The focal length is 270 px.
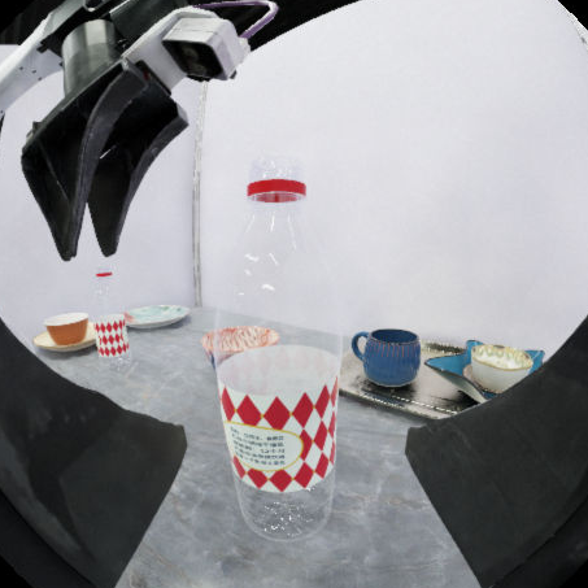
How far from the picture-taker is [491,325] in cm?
40.4

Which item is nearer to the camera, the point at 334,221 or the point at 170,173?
the point at 334,221

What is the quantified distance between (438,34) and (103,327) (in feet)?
2.90

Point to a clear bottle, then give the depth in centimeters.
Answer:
(283,349), 10.2 centimeters

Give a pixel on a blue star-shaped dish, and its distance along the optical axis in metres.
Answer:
(448,365), 0.323 metres

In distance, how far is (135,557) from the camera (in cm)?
9.3

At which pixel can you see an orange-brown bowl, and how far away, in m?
[64, 332], 0.418 m

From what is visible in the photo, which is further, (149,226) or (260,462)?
(149,226)

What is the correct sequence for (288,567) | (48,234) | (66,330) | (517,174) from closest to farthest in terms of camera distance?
(288,567), (517,174), (66,330), (48,234)

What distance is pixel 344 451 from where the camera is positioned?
0.22 m

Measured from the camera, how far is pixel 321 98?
559 mm

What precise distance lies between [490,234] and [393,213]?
196mm

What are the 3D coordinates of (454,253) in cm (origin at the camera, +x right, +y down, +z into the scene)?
(29.7, -7.4, 43.7)

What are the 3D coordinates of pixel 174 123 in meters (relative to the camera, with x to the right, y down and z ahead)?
(-0.088, -0.125, 0.159)

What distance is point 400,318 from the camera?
522 millimetres

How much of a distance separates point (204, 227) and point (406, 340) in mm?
788

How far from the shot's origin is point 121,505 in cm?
4.2

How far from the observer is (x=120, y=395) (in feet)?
0.99

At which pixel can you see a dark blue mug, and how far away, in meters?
(400, 361), 0.319 meters

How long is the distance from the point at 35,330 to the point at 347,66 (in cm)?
109.2

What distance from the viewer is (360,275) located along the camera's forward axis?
569 mm
